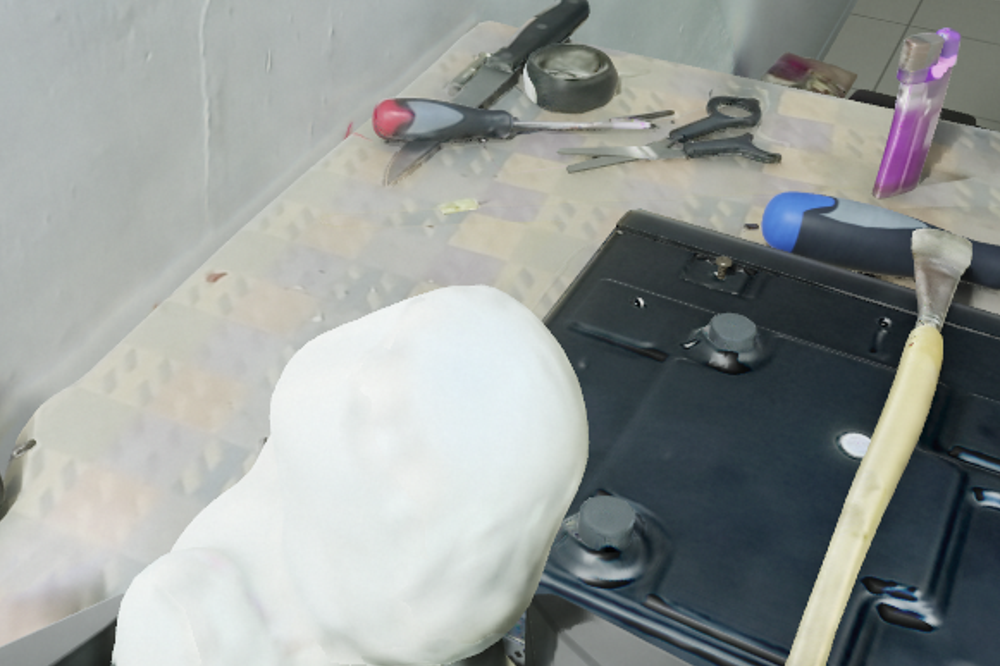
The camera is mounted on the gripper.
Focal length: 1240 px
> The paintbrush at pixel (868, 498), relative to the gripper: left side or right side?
right
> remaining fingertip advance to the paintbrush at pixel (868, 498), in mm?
210
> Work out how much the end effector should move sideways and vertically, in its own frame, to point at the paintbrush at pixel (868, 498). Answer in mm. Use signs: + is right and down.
[138, 86]
